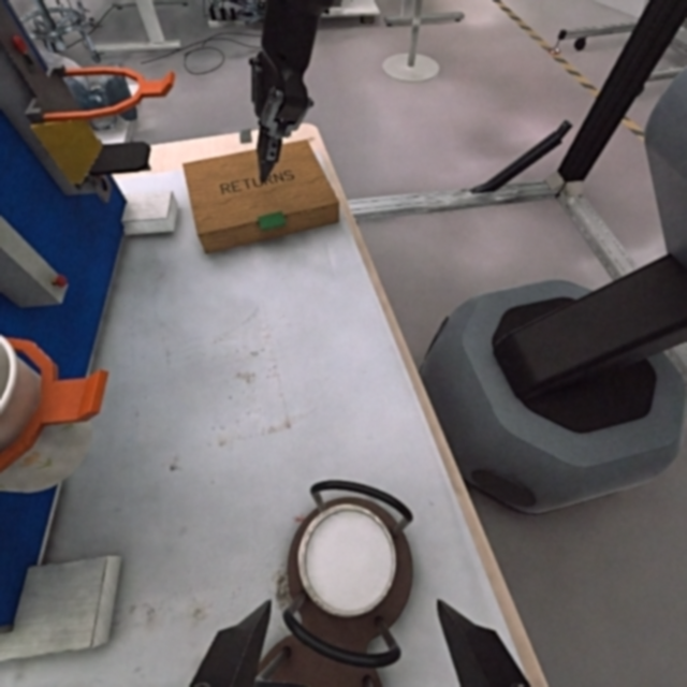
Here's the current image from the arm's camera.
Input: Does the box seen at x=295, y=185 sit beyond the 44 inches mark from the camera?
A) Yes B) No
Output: B
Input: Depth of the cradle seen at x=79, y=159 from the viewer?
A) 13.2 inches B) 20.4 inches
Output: A
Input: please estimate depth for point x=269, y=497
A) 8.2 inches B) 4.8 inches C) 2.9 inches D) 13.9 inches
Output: D
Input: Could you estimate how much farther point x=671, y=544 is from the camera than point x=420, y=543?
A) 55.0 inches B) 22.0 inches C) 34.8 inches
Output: B
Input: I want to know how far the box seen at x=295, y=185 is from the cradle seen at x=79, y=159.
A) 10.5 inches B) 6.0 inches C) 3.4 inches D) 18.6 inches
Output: A
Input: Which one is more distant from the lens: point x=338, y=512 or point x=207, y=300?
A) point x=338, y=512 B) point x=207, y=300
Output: B
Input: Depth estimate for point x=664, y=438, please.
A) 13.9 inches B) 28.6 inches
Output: B
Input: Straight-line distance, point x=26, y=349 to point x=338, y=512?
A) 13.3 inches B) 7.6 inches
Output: B
